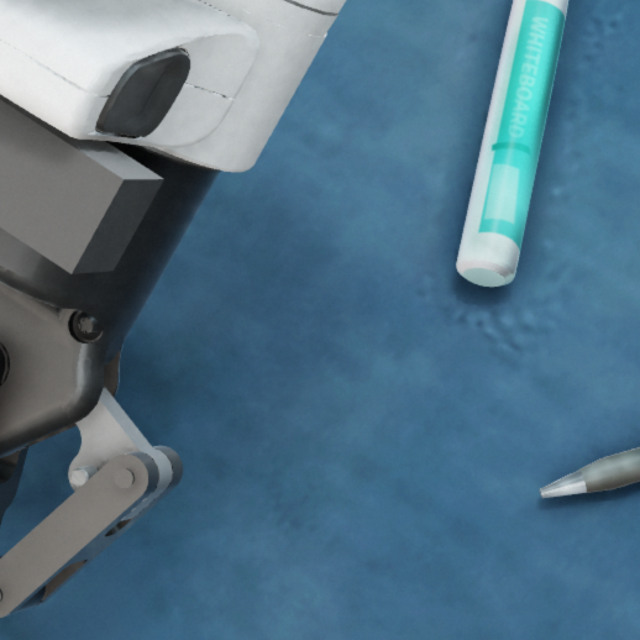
the silver pen seen at (620,462) distance from lens (centimetres) = 88.2
measured distance point (4,351) to the silver pen seen at (620,462) (centimetres) = 21.3
point (298,54) camera range (centimetres) = 73.4
